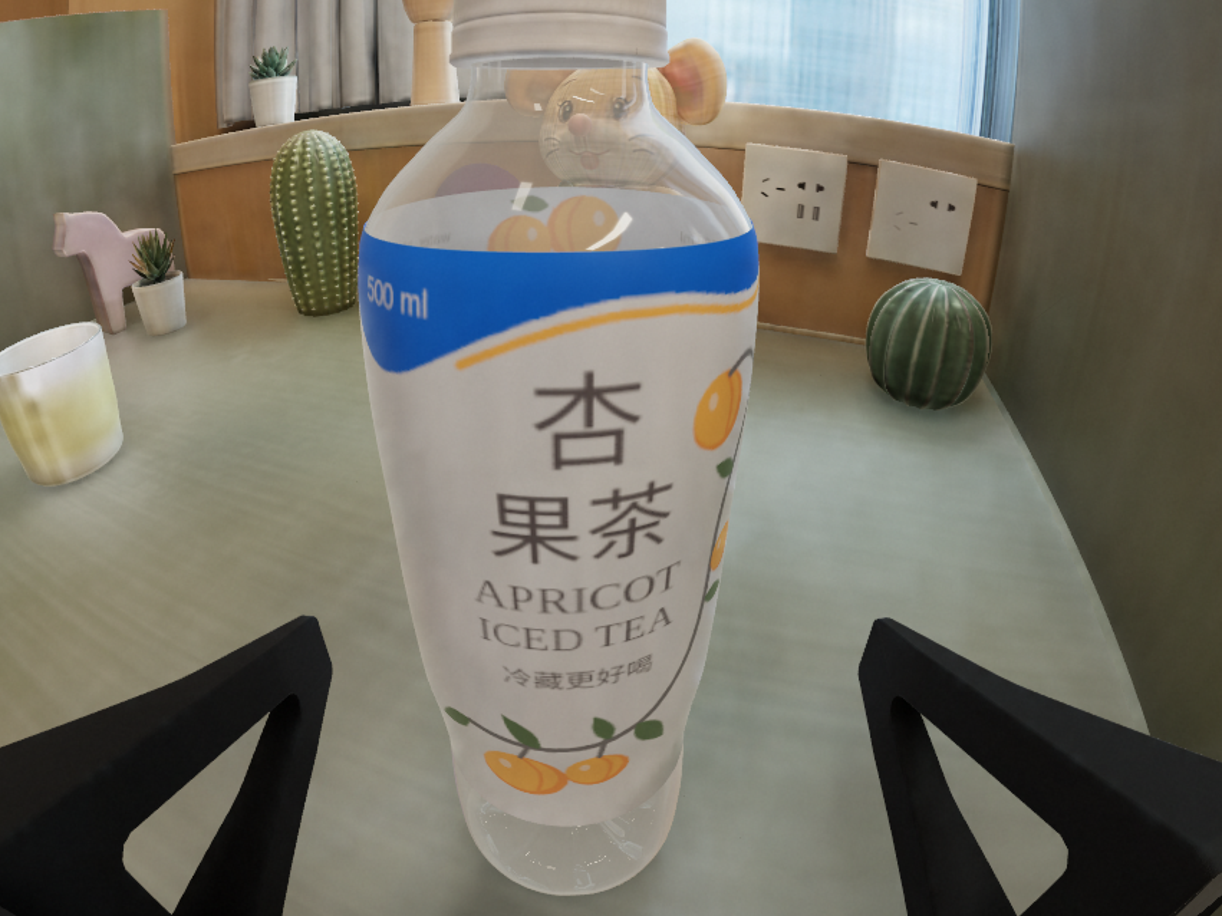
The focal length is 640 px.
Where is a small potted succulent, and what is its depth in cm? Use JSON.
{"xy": [267, 98], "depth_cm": 62.2}
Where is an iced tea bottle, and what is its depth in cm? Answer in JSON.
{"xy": [527, 447], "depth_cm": 7.6}
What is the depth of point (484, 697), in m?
0.103
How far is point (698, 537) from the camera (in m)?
0.094
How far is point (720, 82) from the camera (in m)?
0.426
